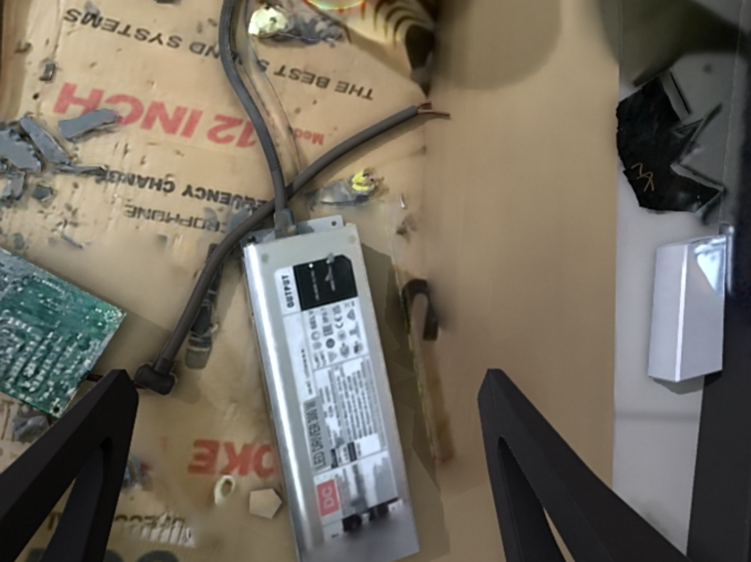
Give an estimate of the overall length of the silver casing. Report lengths in cm. A rough figure will do. Answer: roughly 12 centimetres
If I drew a straight line from the silver power supply at pixel (357, 496) to the green circuit board at pixel (41, 345), how long would it be (cm)? A rough figure will do. Answer: roughly 22 centimetres
